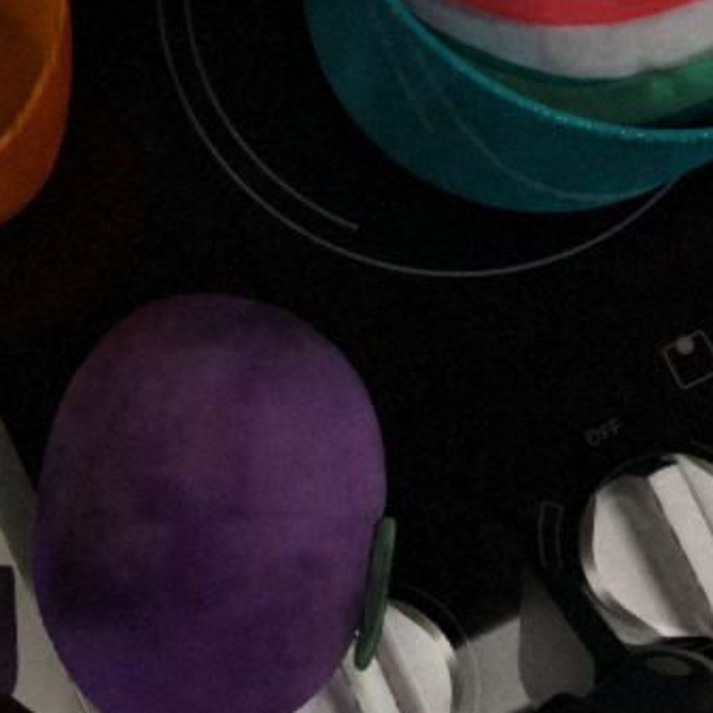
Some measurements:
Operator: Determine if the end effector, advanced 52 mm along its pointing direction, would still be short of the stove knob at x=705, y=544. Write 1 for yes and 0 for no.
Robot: 0
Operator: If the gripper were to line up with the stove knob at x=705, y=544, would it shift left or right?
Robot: Right, that's it.
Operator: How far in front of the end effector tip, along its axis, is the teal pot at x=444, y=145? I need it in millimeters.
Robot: 25 mm from the fingertips.
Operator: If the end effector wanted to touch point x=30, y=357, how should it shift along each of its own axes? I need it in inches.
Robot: The gripper should go 2.1 in left, 1.3 in up and 2.2 in forward.
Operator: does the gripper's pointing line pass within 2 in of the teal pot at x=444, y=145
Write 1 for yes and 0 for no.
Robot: 0
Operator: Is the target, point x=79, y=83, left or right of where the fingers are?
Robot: Looks like left.
